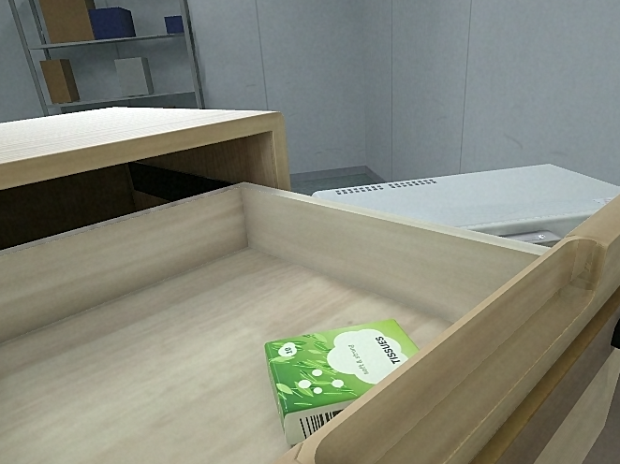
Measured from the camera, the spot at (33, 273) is 29.6 centimetres away.
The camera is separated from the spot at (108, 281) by 33.3 centimetres.
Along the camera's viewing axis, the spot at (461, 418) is 10.9 centimetres out.
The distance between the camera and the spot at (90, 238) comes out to 31.8 centimetres.
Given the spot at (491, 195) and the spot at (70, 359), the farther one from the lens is the spot at (491, 195).
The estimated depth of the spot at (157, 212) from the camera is 35.1 centimetres.
